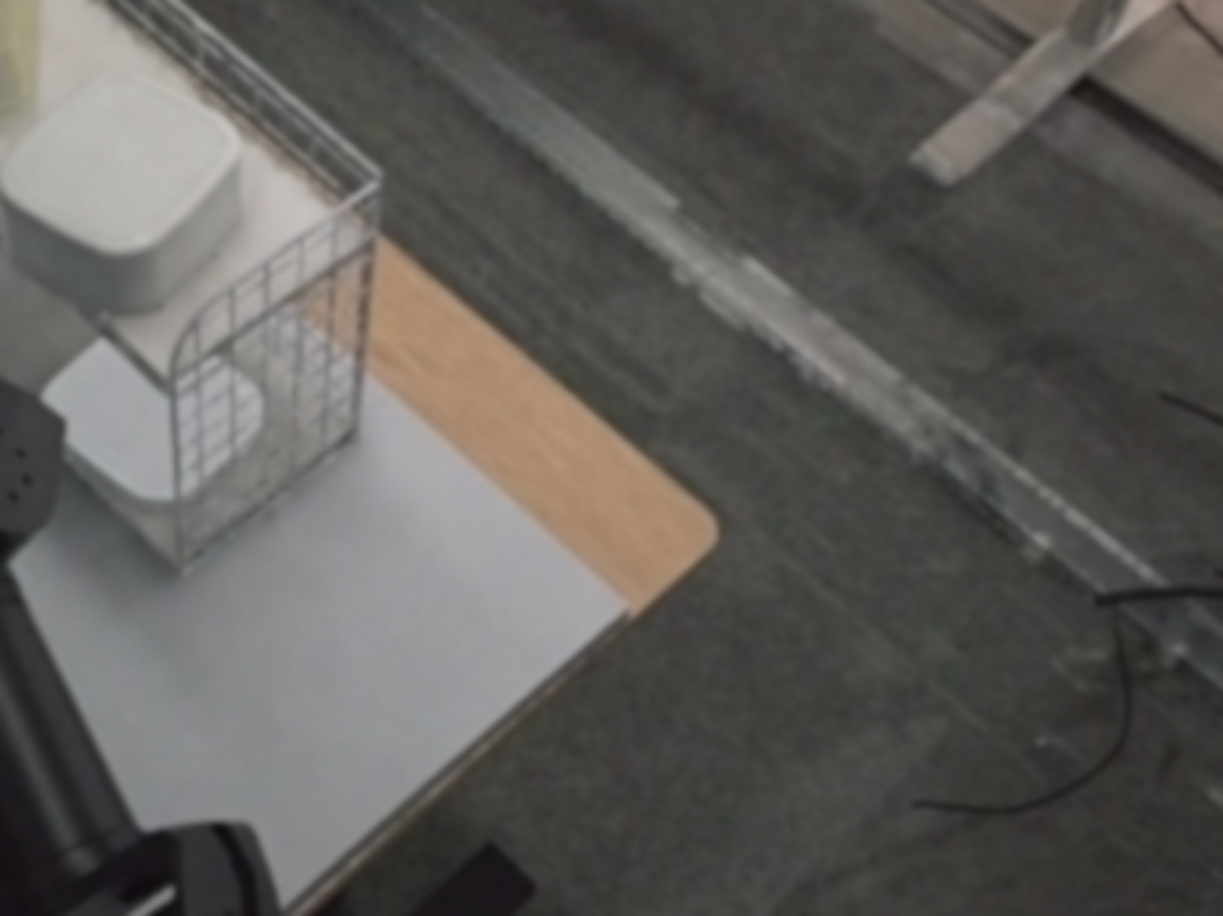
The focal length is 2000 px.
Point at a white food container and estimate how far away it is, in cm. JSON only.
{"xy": [131, 222], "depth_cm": 106.2}
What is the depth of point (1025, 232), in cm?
231.8
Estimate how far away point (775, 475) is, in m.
2.078
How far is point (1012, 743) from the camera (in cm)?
190.6
